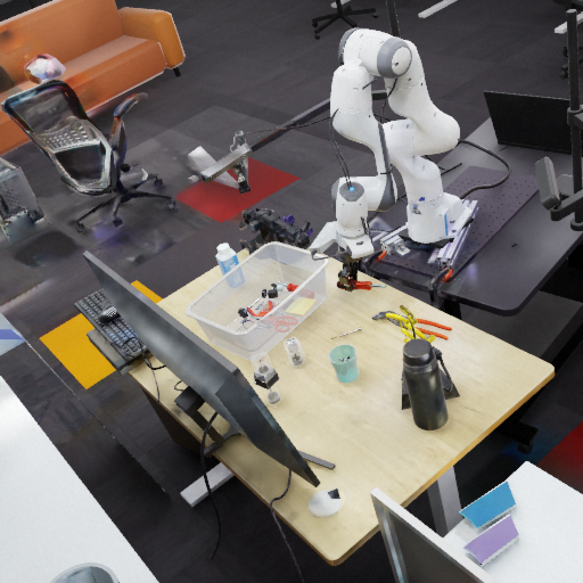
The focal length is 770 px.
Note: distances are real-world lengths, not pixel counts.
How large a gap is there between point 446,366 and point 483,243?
1.877 feet

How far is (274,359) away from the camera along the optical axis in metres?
2.221

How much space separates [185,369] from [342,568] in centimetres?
118.1

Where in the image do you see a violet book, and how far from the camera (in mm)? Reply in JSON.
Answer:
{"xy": [486, 548], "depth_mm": 1649}

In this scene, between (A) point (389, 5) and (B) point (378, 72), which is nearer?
(B) point (378, 72)

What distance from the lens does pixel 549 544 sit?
1657mm

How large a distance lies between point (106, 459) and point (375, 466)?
5.684 feet

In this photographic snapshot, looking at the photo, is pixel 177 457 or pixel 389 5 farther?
pixel 177 457

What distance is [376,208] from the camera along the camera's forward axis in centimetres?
219.4

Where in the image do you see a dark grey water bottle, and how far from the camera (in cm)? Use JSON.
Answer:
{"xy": [423, 379], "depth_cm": 176.3}

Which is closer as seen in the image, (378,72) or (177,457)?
(378,72)

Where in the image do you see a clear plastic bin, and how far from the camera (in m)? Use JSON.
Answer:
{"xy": [236, 336], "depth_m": 2.164}

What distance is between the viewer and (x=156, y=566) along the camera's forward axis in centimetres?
272.3

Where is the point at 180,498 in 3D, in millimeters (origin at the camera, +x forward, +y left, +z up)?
(2951, 424, -788)

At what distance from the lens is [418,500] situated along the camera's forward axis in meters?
2.674

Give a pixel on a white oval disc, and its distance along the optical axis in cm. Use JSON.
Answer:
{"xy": [322, 499], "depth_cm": 177.2}

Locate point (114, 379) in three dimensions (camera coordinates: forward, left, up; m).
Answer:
(3.647, 0.835, -0.416)

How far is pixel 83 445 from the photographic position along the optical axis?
332.7cm

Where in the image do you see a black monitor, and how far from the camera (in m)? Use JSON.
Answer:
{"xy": [240, 410], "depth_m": 1.583}

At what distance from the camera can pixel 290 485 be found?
72.12 inches

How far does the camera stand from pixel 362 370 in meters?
2.091

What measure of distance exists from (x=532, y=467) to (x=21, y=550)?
49.10 inches
